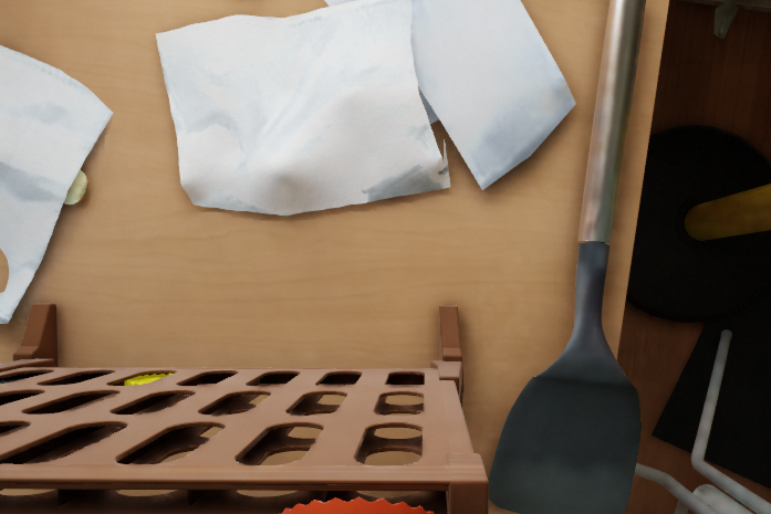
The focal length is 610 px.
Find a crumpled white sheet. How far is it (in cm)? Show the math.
Location: (337, 139)
Edges: (175, 130), (417, 88)
Span in pixels = sqrt((417 - 175)^2 + (130 - 88)^2) = 246 px
Physical span: about 15.2 cm
Depth = focal length * physical span / span in pixels = 610 * 15.2 / 246 = 37.7 cm
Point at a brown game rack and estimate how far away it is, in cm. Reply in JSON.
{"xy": [69, 448], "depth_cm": 21.6}
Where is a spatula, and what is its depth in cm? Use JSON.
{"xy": [594, 444], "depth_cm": 38.1}
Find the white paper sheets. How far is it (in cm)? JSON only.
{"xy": [477, 9], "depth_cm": 37.0}
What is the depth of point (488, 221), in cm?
39.2
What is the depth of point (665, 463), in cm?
115.5
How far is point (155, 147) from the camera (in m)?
0.39
